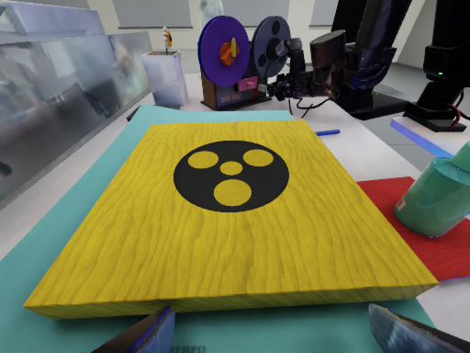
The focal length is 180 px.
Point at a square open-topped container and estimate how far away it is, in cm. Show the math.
Pixel: (172, 83)
Endpoints: (160, 51), (169, 104)
Size in pixels = √((169 − 160)² + (104 − 51)²) = 54 px
Real size ≈ 14.8 cm
Depth = focal length × real size / size in pixels = 180 × 14.8 / 54 = 49.3 cm
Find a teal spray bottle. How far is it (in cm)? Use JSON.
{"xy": [424, 199], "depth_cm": 17.8}
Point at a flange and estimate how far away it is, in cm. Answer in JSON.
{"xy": [226, 75], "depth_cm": 43.1}
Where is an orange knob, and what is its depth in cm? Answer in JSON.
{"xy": [227, 48], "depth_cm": 39.6}
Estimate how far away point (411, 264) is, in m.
0.068
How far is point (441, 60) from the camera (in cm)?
36.6
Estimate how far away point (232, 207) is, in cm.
9.0
